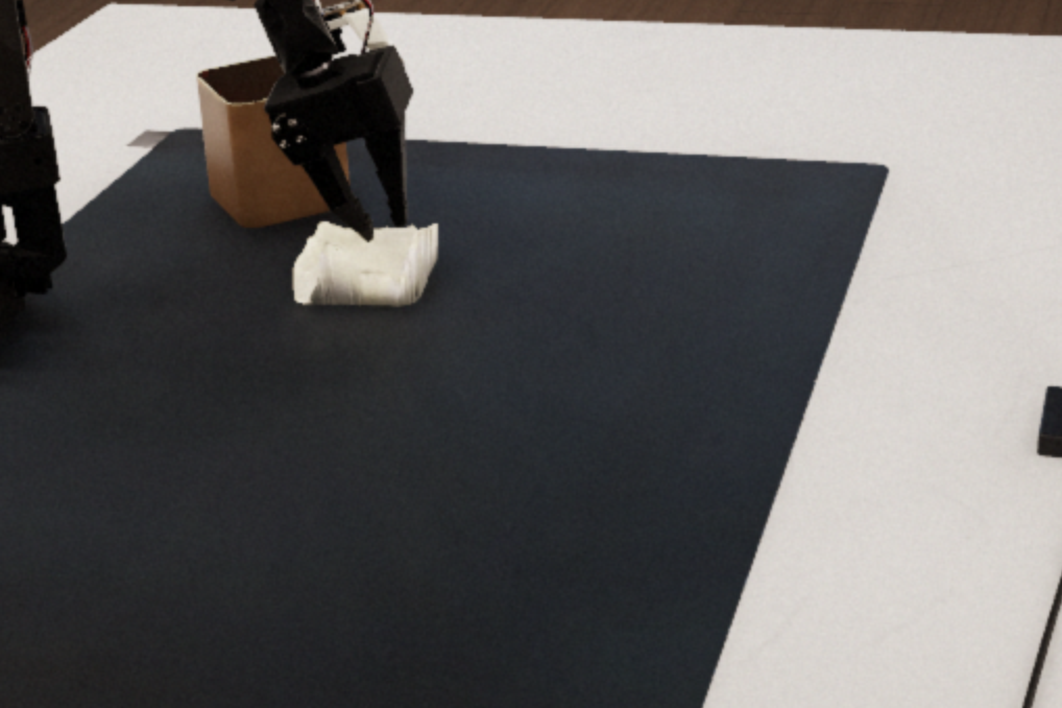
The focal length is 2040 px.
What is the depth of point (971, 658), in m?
0.800
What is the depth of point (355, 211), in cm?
114.7
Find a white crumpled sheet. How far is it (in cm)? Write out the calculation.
Pixel: (345, 264)
Endpoints: (296, 262), (433, 265)
Apparent span = √((433 - 296)² + (265 - 262)²) = 137 px
Actual span ≈ 7.8 cm
Depth = focal length × actual span / apparent span = 2040 × 7.8 / 137 = 116.1 cm
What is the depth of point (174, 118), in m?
1.448
